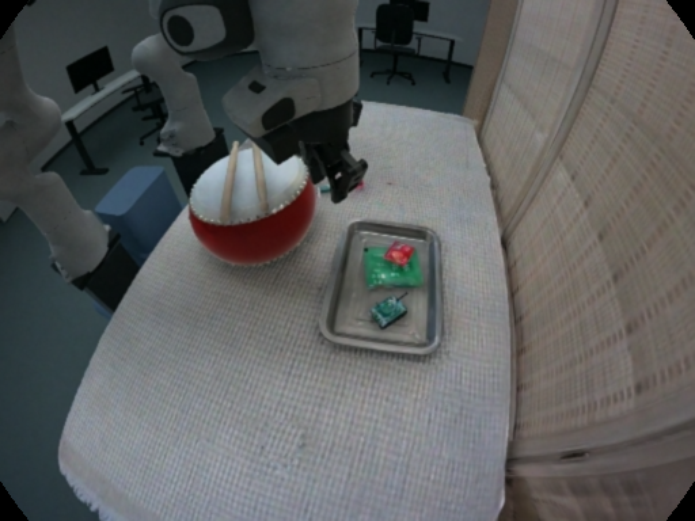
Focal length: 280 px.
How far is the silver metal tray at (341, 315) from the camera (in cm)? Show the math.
Physical size ≈ 19.0 cm
Opposite edges: (328, 278), (443, 294)
Size in the image = √((443 - 328)² + (294 - 278)²) = 116 px
Depth = focal length × physical size / size in the image = 280 × 19.0 / 116 = 45.9 cm
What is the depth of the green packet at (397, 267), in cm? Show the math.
Physical size ≈ 9.8 cm
Opposite edges: (365, 267), (420, 267)
Size in the image = 420 - 365 = 55 px
Depth = focal length × physical size / size in the image = 280 × 9.8 / 55 = 49.9 cm
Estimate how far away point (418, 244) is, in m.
0.528
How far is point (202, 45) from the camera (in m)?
0.159
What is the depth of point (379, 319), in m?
0.415
